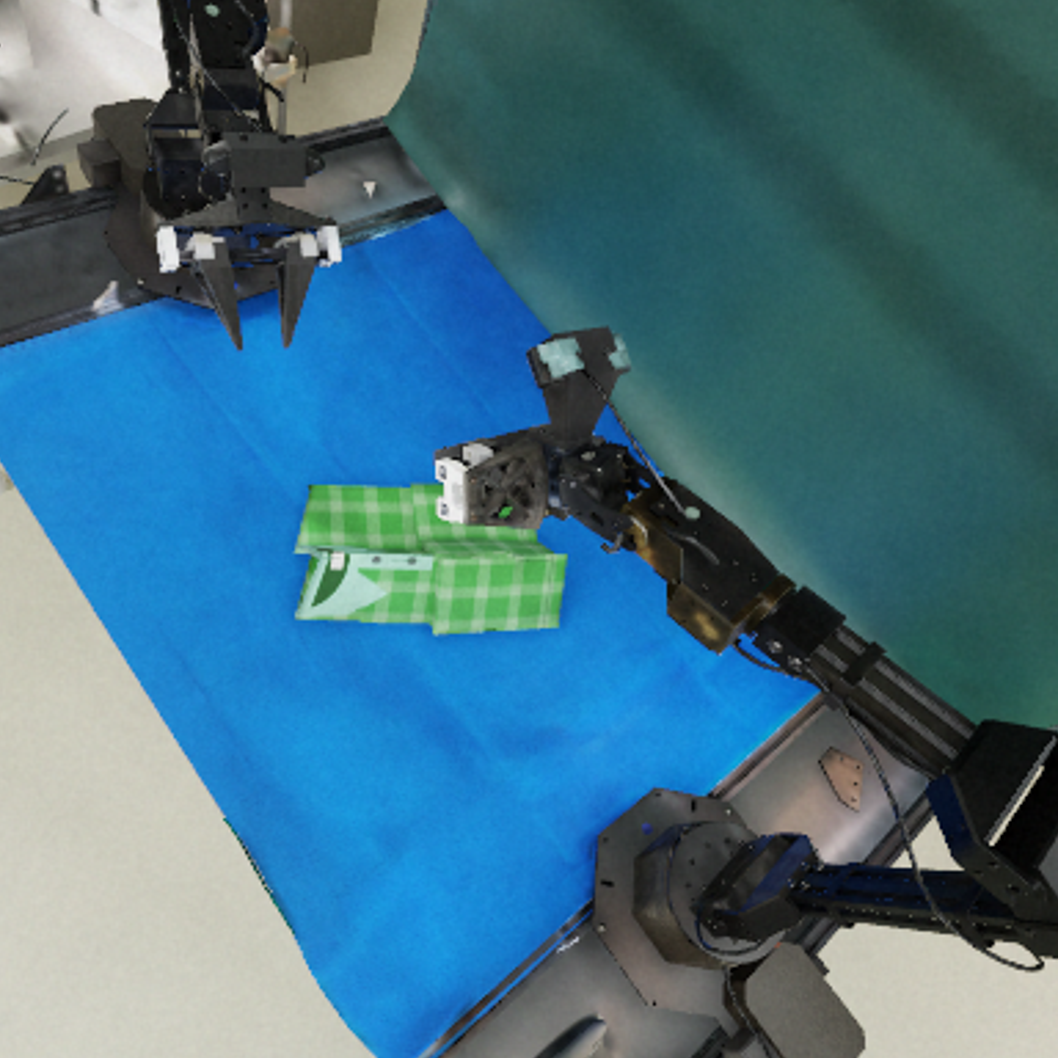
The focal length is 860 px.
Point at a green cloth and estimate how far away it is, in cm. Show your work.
Position in the image: (436, 557)
Edge pixels: (311, 557), (567, 557)
Apparent size = 567 - 311 = 256 px
Physical size ≈ 27.6 cm
Distance = focal length × physical size / apparent size = 860 × 27.6 / 256 = 92.7 cm
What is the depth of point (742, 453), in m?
1.072
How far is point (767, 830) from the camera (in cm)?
94.5
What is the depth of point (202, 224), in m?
0.719
